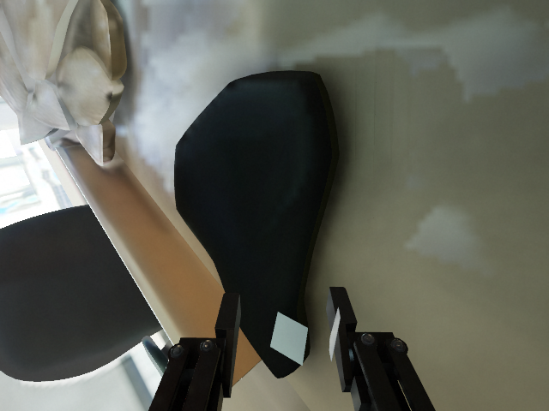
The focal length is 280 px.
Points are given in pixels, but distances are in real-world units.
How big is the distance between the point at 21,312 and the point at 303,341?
999 mm

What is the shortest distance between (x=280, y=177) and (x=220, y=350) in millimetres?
84

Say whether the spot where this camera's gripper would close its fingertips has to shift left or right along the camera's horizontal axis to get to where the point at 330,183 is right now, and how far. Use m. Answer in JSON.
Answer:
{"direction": "right", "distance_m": 0.025}

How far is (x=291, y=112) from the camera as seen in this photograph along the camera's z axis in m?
0.129

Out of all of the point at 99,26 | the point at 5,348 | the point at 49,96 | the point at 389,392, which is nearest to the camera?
the point at 389,392

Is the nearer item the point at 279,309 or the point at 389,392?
the point at 389,392

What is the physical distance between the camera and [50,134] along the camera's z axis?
1.368 feet

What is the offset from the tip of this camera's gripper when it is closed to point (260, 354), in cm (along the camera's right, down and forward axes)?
(-1.7, 9.0, 12.5)

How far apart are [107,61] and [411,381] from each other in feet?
1.223

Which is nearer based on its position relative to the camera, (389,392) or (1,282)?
(389,392)

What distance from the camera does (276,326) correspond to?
7.45 inches

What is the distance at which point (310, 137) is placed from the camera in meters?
0.126

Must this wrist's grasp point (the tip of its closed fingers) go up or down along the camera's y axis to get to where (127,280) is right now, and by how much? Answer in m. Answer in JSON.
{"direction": "down", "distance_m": 0.215}

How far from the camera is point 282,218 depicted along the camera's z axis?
15.5 cm

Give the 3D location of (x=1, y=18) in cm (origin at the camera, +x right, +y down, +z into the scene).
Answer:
(-31.7, -21.8, 32.0)

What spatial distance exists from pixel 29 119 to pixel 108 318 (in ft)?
2.445

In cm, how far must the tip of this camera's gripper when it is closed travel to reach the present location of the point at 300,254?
4.5

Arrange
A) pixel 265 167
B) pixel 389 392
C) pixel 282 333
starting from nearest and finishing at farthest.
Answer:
pixel 389 392
pixel 265 167
pixel 282 333

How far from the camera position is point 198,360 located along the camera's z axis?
9.6 cm

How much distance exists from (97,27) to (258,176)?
0.274 m

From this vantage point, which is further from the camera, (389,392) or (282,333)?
(282,333)

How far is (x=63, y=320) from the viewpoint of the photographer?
0.846 m

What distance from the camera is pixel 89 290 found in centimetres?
89.1

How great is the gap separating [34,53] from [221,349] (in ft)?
1.323

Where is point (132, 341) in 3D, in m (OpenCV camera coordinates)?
(-0.496, 0.475, 0.963)

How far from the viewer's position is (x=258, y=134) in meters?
0.150

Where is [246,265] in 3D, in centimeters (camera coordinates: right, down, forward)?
(-2.1, 4.4, 20.5)
